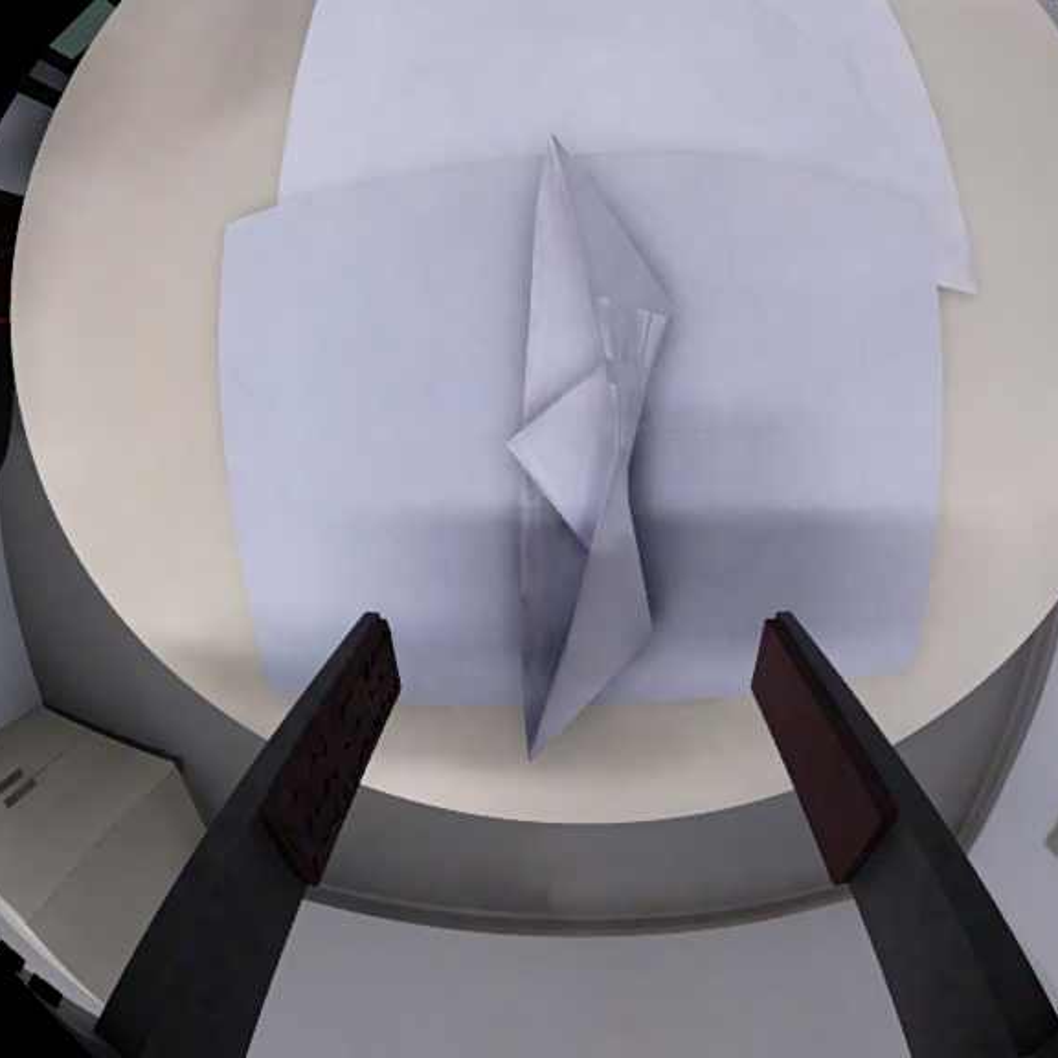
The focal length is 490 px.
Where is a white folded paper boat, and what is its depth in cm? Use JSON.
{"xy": [581, 382], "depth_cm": 15.0}
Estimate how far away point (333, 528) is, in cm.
16.9
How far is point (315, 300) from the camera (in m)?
0.149
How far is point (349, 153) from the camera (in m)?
0.138
